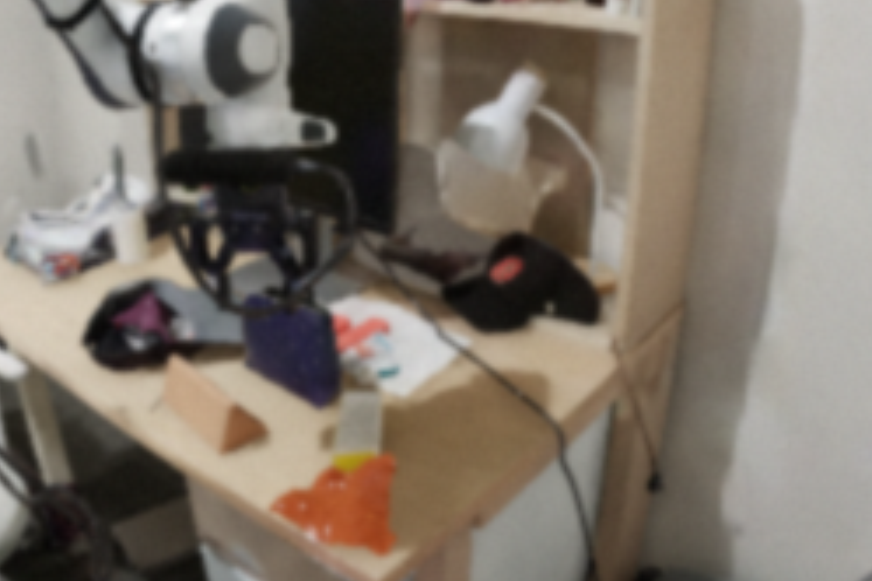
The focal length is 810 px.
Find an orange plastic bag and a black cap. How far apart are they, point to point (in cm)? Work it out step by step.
Orange plastic bag: pixel (365, 502), depth ≈ 84.1 cm
Black cap: pixel (523, 267), depth ≈ 127.5 cm
Offset in the image plane ≈ 32.3 cm
Depth offset = 127.5 - 84.1 = 43.4 cm
Straight-line distance = sqrt(offset in the image plane^2 + depth offset^2) = sqrt(32.3^2 + 43.4^2) = 54.1 cm
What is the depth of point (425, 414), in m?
1.040
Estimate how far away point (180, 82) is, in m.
0.678
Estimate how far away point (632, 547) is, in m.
1.520
